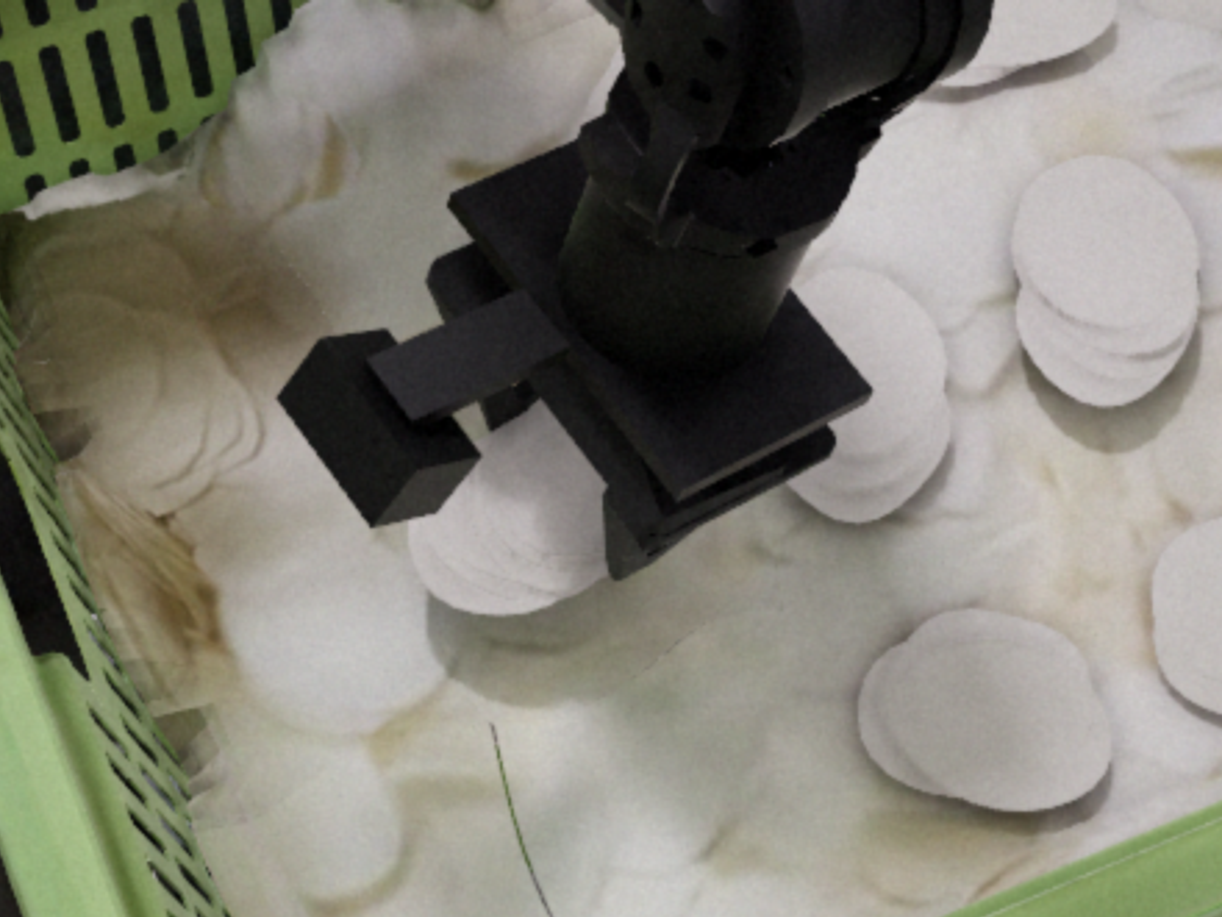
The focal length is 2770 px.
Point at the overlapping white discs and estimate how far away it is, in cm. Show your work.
Position in the image: (995, 726)
Edge pixels: (864, 679), (1110, 737)
Apparent size = √((1110 − 864)² + (737 − 679)²) = 253 px
Real size ≈ 7.5 cm
Distance = focal length × real size / apparent size = 2770 × 7.5 / 253 = 82.1 cm
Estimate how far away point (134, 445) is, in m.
0.838
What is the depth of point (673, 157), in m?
0.615
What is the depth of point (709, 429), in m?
0.699
